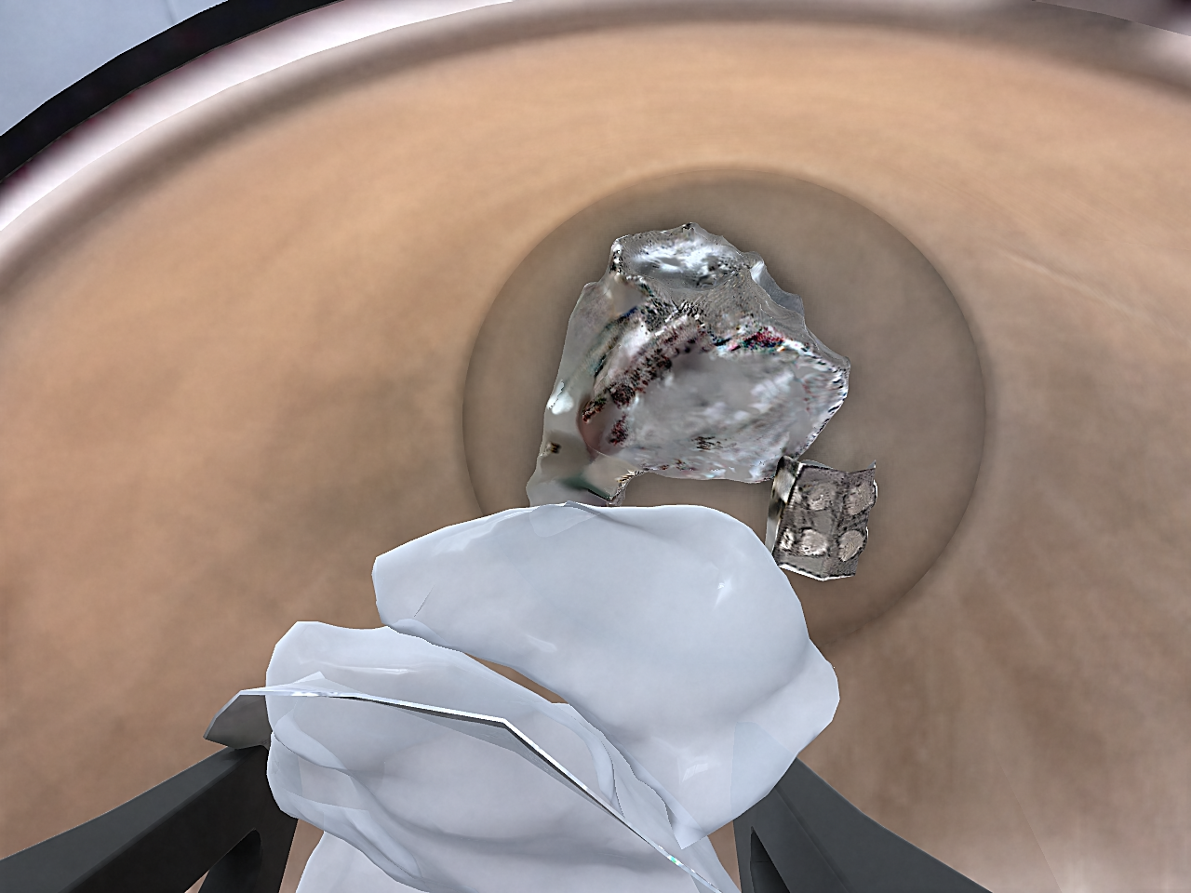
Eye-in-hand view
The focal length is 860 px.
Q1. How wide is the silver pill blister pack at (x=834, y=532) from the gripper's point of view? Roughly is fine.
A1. 3 cm

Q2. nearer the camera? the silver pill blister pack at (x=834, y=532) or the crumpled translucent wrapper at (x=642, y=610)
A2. the crumpled translucent wrapper

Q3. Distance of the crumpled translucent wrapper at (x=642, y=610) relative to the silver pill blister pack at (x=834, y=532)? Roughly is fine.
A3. 22 cm

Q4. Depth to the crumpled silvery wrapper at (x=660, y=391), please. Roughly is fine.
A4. 29 cm

